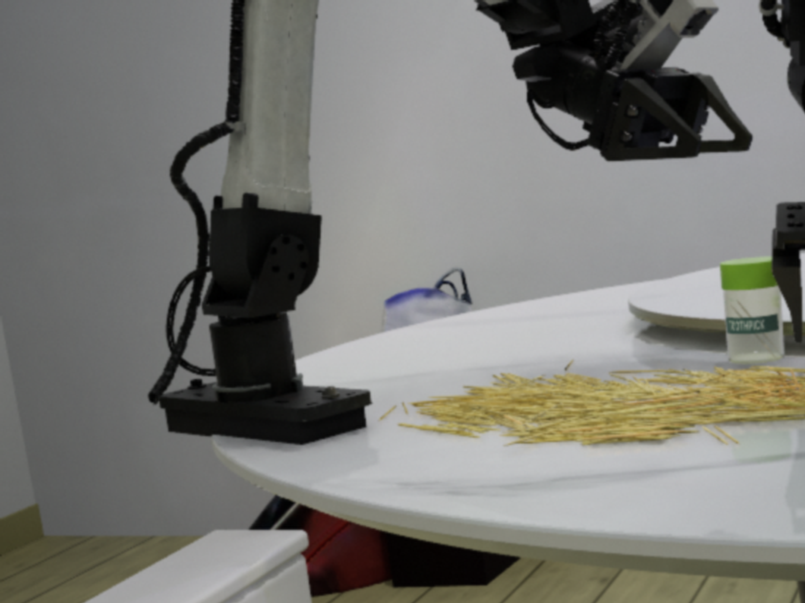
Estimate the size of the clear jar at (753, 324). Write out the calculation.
Physical size ≈ 6.0 cm
Edge pixels: (751, 289), (757, 362)
Size in the image = √((757 − 751)² + (362 − 289)²) = 73 px
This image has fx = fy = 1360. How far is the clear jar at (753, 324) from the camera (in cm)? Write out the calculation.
Depth = focal length × physical size ÷ size in the image = 1360 × 6.0 ÷ 73 = 111.8 cm
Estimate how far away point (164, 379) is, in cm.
109.2
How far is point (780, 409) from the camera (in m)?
0.91
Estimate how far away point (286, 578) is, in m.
2.47
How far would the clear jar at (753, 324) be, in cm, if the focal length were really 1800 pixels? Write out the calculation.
Depth = focal length × physical size ÷ size in the image = 1800 × 6.0 ÷ 73 = 147.9 cm
